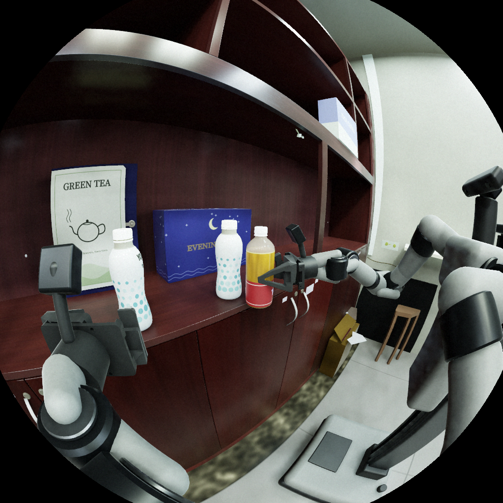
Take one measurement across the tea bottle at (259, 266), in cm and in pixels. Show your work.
Actual span: about 16.6 cm
Edge pixels: (259, 308), (260, 236)
Apparent span = sqrt((260 - 259)^2 + (308 - 236)^2) = 72 px
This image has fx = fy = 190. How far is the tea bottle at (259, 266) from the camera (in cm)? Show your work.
Distance = focal length * actual span / apparent span = 190 * 16.6 / 72 = 43.8 cm
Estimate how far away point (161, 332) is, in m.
0.333
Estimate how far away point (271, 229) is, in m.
1.105
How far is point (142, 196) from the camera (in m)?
0.578
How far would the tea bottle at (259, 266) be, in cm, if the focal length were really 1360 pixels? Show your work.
Distance = focal length * actual span / apparent span = 1360 * 16.6 / 72 = 313.6 cm
